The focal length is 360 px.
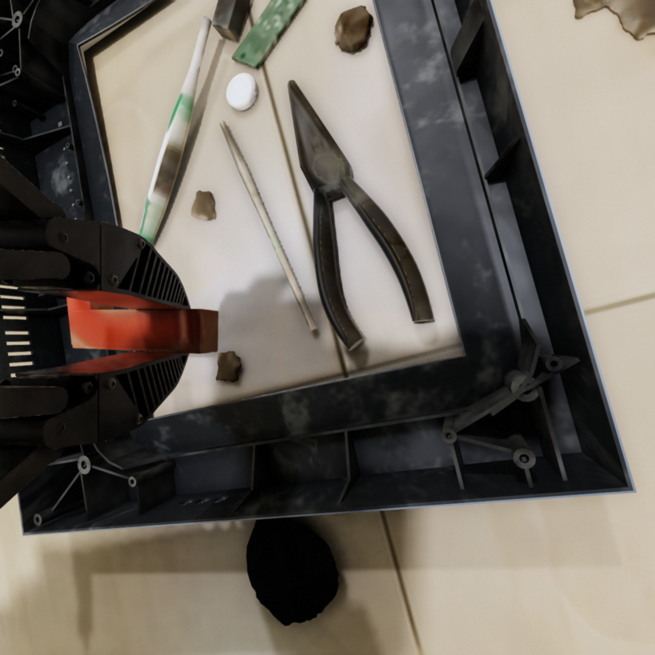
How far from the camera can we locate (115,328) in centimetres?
17.9

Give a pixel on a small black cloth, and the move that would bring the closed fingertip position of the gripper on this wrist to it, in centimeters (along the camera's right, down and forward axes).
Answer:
[285,546], offset (5.7, 11.8, 2.1)

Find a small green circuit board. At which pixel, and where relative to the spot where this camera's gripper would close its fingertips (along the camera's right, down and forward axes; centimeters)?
[260,34], offset (3.8, -18.6, 5.2)

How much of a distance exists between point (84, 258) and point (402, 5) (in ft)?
0.69

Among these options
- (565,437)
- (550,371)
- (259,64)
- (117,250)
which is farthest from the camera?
(259,64)

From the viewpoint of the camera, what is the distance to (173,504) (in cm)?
22.5

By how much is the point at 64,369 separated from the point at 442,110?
0.678 feet

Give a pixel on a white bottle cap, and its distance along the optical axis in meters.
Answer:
(237, 87), 0.231 meters

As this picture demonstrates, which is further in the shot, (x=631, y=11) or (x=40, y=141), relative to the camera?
(x=40, y=141)

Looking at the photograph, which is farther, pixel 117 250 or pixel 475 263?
pixel 475 263

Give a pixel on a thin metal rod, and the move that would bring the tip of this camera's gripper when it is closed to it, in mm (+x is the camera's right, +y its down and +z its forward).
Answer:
(300, 297), offset (64, -19, 38)

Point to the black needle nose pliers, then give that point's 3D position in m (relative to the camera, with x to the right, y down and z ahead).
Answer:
(324, 165), at (-0.002, -0.091, 0.205)

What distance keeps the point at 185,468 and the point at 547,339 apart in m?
0.23

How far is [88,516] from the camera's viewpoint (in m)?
0.23

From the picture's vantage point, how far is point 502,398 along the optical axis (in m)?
0.15

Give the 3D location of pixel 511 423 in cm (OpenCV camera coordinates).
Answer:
(8.9, 4.7, 17.6)

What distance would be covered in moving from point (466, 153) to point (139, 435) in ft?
0.87

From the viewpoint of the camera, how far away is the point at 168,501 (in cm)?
23.5

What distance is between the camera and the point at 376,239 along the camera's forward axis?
19.4 centimetres

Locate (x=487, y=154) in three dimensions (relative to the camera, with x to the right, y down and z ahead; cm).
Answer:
(8.0, -8.6, 18.2)

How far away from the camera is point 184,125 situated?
236 millimetres

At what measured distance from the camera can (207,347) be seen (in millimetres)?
167
